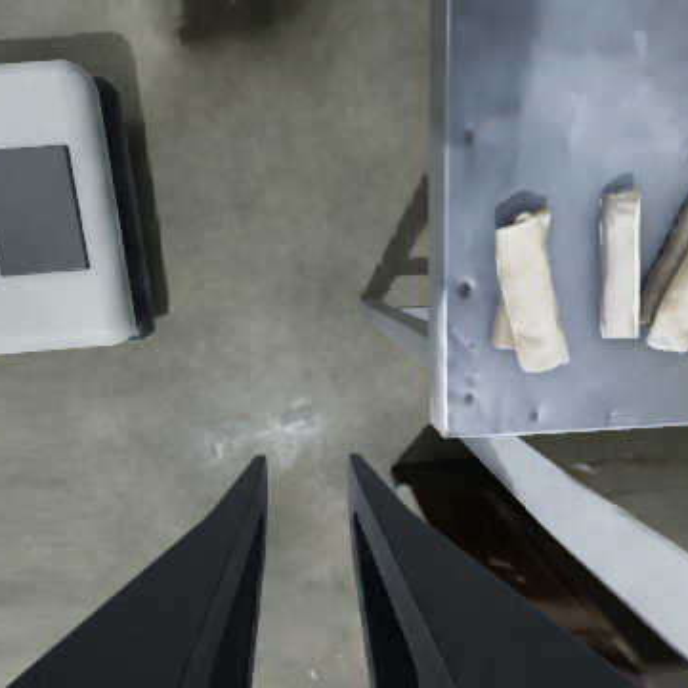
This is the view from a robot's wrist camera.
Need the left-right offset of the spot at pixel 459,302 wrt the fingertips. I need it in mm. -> Around 112mm to the right.
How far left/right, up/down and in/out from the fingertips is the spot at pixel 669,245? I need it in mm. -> The fingertips need to go 253mm to the right, 24mm up and 185mm forward.
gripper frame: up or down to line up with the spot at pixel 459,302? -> For pointing at the spot at pixel 459,302, the required vertical shift in the gripper frame is down.
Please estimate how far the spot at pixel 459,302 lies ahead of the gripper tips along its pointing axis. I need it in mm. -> Roughly 183mm ahead of the tips.
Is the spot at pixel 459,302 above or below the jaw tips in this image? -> The spot at pixel 459,302 appears above the jaw tips in the image.
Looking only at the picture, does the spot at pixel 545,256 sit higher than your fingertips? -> Yes.
